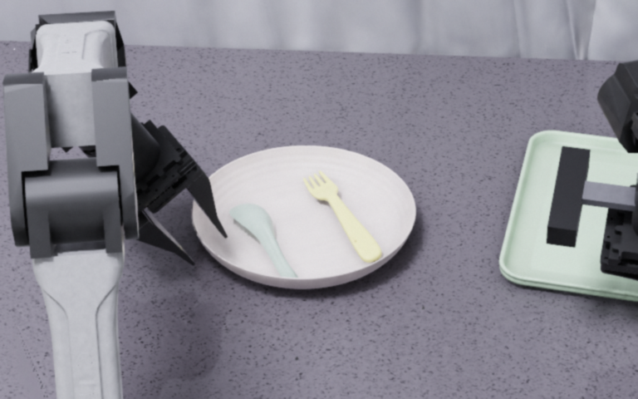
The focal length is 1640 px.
Question: For this image, determine the depth of the pale green spoon at [265, 230].
Answer: I'd estimate 1.59 m.

Question: Please verify whether the lens is less than 0.7 m from the yellow fork at [358, 238]. Write 1 for yes and 0 for no.
Answer: 0

Question: How much extra depth does the spot at [135, 46] have over the spot at [359, 236]?
Answer: The spot at [135, 46] is farther by 0.33 m.

Question: The spot at [410, 225] or the spot at [68, 316]: which one is nearer the camera?
Answer: The spot at [68, 316], I think.

Question: Which is at a greater distance from the camera, the spot at [340, 114] or the spot at [592, 312]?
Answer: I'd go with the spot at [340, 114].

Question: Depth of the spot at [566, 10] from the viewer?
Answer: It's 1.90 m away.

Question: How far is the yellow fork at [358, 238] to the spot at [135, 46]?
Answer: Somewhere around 0.47 m.

Question: how far away is the pale green spoon at [265, 230] from the spot at [566, 10]
Answer: Close to 0.52 m.

